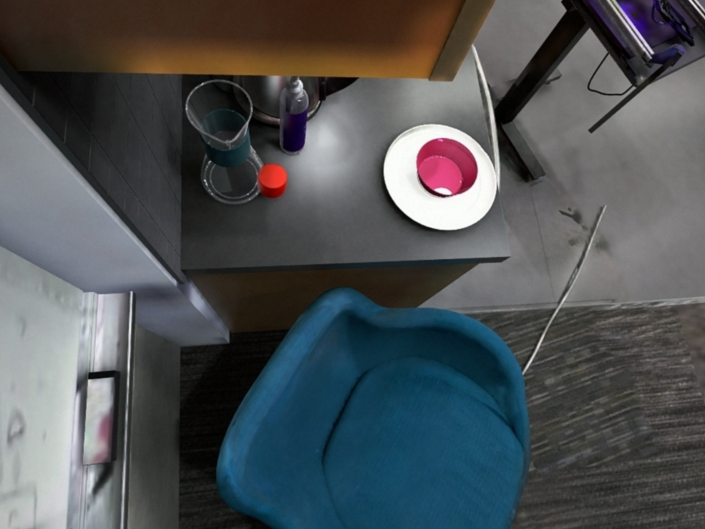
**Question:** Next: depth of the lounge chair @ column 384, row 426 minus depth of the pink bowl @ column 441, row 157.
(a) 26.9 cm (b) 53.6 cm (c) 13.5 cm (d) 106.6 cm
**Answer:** a

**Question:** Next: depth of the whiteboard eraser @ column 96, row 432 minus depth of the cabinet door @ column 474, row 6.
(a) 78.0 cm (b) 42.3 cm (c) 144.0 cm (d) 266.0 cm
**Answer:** b

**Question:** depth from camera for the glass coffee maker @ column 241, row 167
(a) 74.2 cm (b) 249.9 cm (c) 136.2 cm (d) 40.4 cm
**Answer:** a

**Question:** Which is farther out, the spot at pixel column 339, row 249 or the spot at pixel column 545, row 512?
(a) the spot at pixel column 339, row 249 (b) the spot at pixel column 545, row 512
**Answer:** b

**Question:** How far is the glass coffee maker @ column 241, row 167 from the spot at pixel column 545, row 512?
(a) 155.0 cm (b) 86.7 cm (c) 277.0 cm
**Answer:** a

